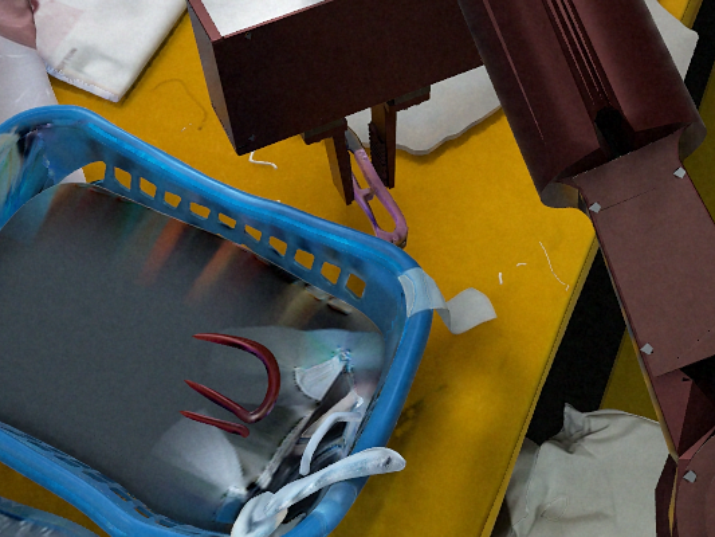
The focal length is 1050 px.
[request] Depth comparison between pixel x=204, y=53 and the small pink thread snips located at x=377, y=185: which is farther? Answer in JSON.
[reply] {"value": "small pink thread snips located at x=377, y=185"}
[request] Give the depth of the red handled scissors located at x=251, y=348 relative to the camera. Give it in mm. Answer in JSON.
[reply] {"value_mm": 613}
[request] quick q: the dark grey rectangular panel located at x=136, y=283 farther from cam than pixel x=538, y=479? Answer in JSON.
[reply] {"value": false}
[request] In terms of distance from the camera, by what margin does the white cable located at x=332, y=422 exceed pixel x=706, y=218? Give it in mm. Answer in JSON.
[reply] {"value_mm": 224}
